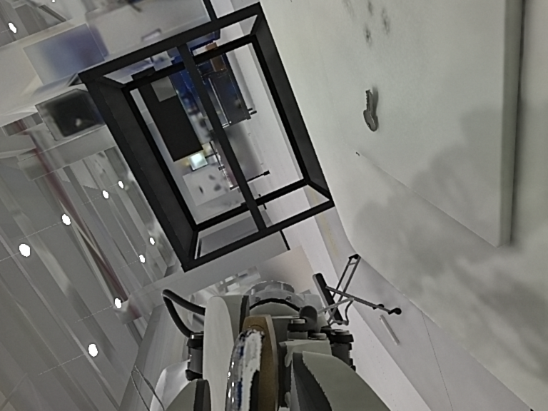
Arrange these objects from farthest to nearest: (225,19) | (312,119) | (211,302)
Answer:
(225,19) → (312,119) → (211,302)

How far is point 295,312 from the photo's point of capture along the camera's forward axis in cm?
23.4

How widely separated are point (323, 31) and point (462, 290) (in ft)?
0.78

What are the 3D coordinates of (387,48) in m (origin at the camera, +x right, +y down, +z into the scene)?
(0.069, -0.095, 0.207)

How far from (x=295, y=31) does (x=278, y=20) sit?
0.06 metres

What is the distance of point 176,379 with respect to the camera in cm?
51.5

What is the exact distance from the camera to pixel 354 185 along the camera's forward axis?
1.344 feet

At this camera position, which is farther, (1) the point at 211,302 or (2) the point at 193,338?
(2) the point at 193,338

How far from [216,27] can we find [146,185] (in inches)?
23.89

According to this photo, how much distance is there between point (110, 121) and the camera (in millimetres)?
1184

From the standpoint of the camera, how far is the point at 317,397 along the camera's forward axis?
0.06 m

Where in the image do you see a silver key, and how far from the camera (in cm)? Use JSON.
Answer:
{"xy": [369, 118], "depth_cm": 26.4}

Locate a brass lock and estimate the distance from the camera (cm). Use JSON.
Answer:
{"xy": [252, 368], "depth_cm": 7.5}

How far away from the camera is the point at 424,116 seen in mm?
200

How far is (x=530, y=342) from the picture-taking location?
208 mm

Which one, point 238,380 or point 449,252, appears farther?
point 449,252

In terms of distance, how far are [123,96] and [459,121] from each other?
5.578 ft

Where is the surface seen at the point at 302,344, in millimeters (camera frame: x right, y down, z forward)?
(11, 55, 134)

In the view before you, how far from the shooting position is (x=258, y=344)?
0.272ft
